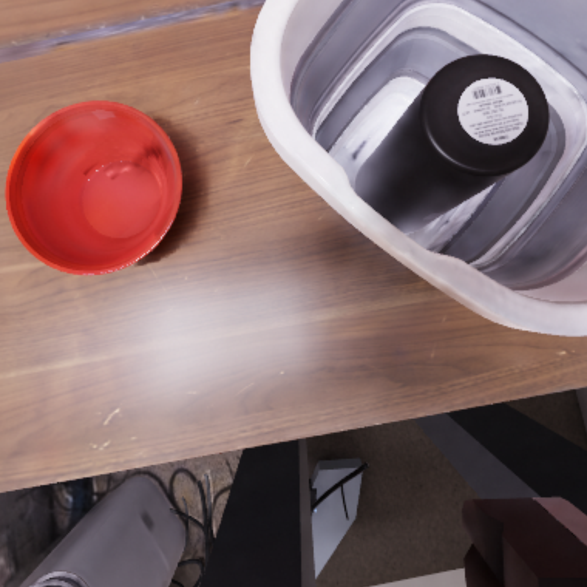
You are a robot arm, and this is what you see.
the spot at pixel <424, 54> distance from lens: 0.285m
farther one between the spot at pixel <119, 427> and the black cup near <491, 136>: The spot at pixel <119, 427>
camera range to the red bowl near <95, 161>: 0.338m
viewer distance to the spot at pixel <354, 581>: 1.279m
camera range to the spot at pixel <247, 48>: 0.341m
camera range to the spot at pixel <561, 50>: 0.227m
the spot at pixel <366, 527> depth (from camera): 1.269m
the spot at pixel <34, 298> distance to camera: 0.358m
